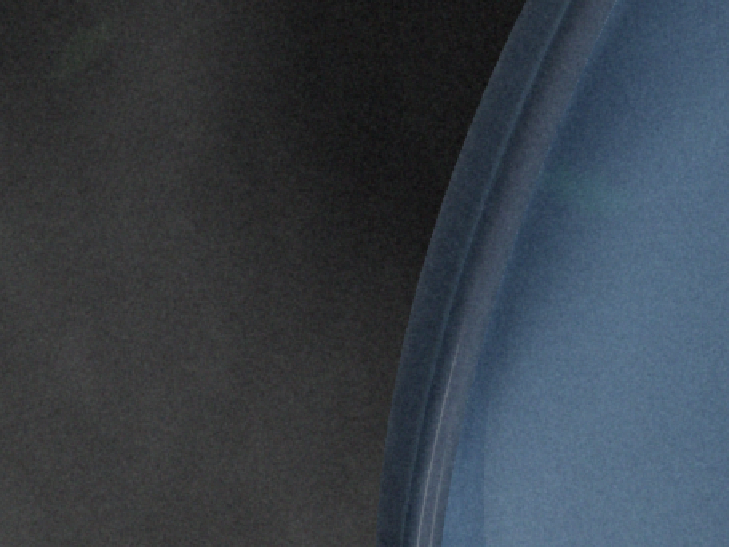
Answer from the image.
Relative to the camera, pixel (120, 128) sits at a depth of 189 mm.
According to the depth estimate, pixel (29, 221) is 186 mm from the camera.
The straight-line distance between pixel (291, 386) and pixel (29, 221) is 51 mm.
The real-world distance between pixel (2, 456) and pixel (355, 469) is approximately 59 mm.
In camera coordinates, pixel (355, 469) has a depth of 229 mm.
